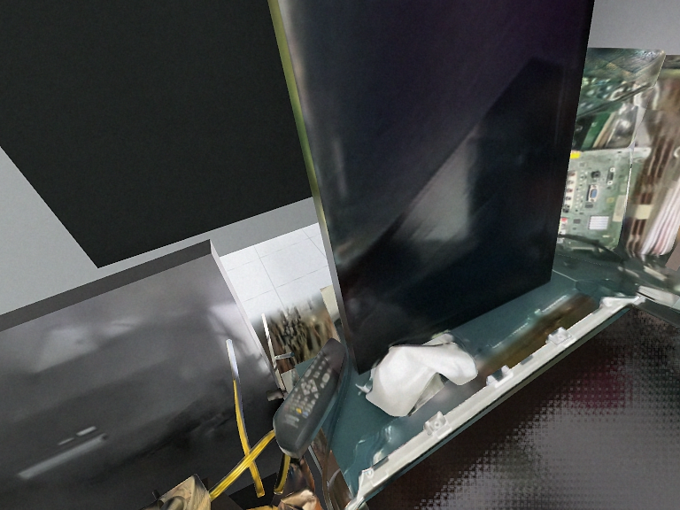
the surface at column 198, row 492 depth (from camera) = 38.5 cm
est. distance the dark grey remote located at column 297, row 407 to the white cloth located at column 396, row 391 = 14.3 cm
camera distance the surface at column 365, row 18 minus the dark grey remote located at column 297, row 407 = -13.6 cm
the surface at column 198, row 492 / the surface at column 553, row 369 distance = 47.1 cm
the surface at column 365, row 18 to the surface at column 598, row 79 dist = 43.1 cm
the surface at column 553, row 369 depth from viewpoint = 38.3 cm
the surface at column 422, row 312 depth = 49.1 cm
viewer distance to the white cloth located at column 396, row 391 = 43.0 cm
